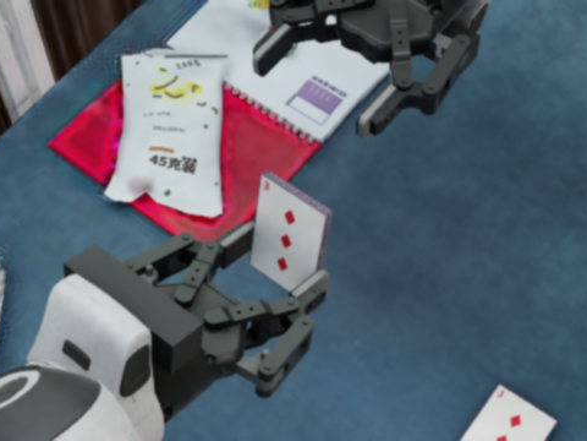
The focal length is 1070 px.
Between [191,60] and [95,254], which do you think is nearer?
[95,254]

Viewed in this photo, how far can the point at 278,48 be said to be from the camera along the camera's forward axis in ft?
2.53

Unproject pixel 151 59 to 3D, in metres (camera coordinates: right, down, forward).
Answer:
(-0.151, -0.170, 1.139)

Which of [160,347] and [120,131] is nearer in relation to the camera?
[160,347]

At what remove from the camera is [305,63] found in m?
1.14

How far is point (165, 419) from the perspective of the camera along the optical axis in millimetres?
666

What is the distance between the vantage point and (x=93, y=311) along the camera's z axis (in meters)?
0.60

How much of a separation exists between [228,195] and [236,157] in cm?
4.6

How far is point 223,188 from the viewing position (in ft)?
3.50

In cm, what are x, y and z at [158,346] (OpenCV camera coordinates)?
(-7.7, 7.1, 61.0)

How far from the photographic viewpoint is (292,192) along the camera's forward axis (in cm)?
72.9

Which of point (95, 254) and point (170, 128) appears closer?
point (95, 254)

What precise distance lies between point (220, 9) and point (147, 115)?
0.18m

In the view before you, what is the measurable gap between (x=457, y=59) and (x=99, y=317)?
317 mm

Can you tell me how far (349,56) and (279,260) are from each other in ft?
1.41

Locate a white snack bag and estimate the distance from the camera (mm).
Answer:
(155, 121), 1079 mm

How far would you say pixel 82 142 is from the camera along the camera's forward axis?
110.0 centimetres

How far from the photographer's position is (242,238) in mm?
770
